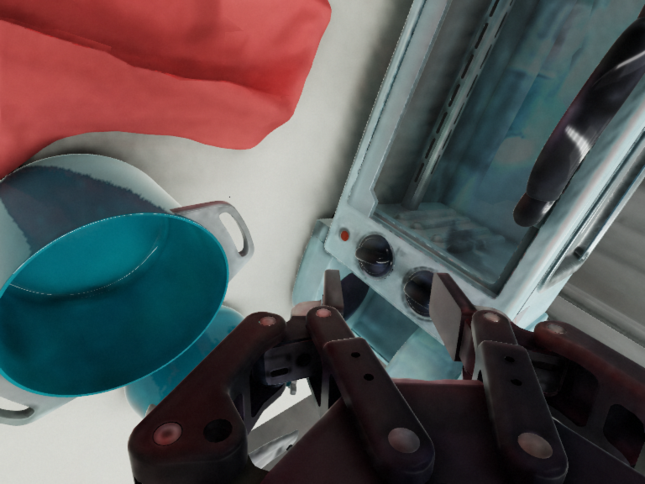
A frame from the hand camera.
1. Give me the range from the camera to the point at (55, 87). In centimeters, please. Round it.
Approximately 17 centimetres.
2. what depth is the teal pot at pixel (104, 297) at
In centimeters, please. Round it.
Approximately 26 centimetres.
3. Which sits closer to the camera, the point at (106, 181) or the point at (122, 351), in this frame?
The point at (106, 181).
